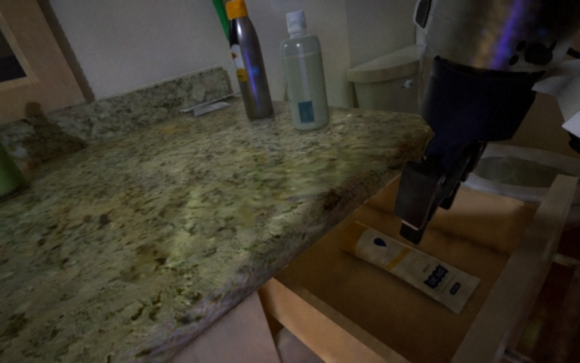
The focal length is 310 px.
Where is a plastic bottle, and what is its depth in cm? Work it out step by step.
Location: (298, 85)
Edge pixels: (297, 30), (314, 129)
Size in pixels = √((314 - 297)² + (129 - 30)²) = 100 px
Actual size ≈ 13.7 cm
Depth = focal length · actual size / size in pixels = 310 · 13.7 / 100 = 42.5 cm
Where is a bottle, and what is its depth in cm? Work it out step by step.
Location: (243, 36)
Edge pixels: (235, 71), (264, 65)
Size in pixels = √((264 - 235)² + (71 - 65)²) = 30 px
Actual size ≈ 5.1 cm
Depth = focal length · actual size / size in pixels = 310 · 5.1 / 30 = 52.7 cm
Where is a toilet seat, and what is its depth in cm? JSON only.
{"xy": [560, 159], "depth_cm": 101.6}
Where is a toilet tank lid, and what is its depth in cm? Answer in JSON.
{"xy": [377, 72], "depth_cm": 98.9}
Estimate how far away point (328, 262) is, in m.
0.42
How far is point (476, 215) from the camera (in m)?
0.38
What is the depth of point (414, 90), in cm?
105.9
